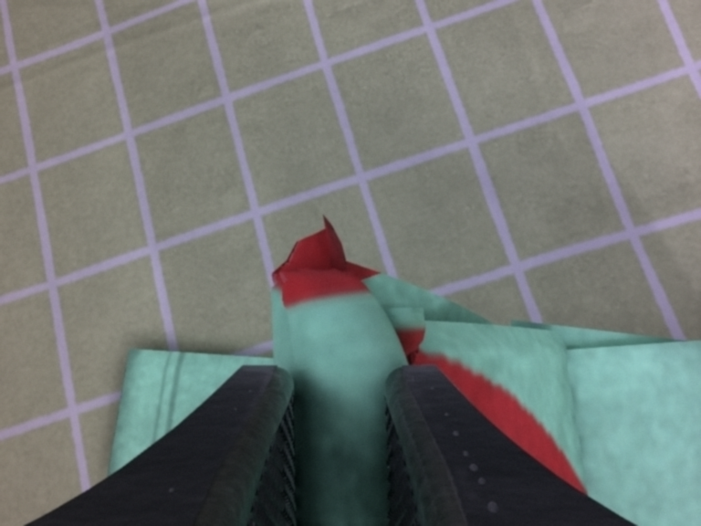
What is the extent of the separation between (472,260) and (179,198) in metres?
0.106

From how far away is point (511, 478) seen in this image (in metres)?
0.065

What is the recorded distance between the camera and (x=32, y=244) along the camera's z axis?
307mm

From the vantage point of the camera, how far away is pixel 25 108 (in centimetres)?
32.4

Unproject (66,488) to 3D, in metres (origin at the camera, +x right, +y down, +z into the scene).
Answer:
(-0.093, 0.074, 0.278)

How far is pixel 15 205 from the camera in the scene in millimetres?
313

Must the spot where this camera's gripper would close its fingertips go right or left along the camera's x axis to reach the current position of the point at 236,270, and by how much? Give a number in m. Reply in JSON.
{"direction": "left", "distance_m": 0.038}

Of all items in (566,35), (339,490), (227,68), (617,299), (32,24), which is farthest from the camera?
(32,24)

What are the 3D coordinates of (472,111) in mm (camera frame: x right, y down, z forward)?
(42, -52, 291)

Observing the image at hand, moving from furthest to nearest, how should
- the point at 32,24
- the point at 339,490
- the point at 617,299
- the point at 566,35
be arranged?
the point at 32,24 > the point at 566,35 > the point at 617,299 > the point at 339,490

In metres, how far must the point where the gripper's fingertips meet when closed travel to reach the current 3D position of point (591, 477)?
0.074

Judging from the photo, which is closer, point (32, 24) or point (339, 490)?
point (339, 490)

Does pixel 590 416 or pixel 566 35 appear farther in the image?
pixel 566 35

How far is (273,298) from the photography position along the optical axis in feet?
0.367

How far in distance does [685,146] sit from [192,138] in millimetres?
170

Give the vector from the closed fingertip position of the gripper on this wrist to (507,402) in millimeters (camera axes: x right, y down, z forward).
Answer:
(27, 2, 37)

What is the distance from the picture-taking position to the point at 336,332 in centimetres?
9.7

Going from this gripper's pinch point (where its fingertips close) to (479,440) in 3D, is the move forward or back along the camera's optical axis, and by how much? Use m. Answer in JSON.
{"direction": "back", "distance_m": 0.029}

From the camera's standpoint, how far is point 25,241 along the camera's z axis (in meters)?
0.308

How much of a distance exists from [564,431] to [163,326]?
16.9 cm

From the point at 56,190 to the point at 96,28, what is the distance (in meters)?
0.068

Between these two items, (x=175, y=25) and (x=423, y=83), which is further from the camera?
(x=175, y=25)

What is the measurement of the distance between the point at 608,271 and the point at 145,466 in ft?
0.731

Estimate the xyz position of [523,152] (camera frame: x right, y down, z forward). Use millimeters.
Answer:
(58, -37, 283)

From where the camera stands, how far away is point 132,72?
0.320 m

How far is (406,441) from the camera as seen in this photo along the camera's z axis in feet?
0.247

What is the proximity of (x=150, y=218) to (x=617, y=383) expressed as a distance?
0.189m
